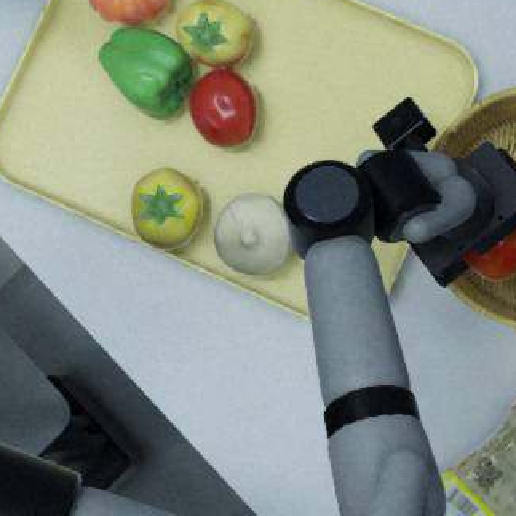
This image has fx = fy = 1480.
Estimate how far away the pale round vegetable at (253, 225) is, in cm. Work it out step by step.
True size: about 7.6 cm
Edge pixels: (253, 193), (253, 274)
Size in pixels = 274 - 193 = 81 px
Depth = focal length * true size / size in pixels = 1480 * 7.6 / 81 = 138.9 cm
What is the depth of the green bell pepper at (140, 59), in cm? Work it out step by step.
True size: about 9.3 cm
Edge pixels: (113, 32), (182, 102)
Size in pixels = sqrt((182 - 113)^2 + (102 - 32)^2) = 98 px
Depth = focal length * true size / size in pixels = 1480 * 9.3 / 98 = 140.4 cm
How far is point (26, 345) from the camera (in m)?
1.99
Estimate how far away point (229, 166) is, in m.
1.44
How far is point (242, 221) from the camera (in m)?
1.36
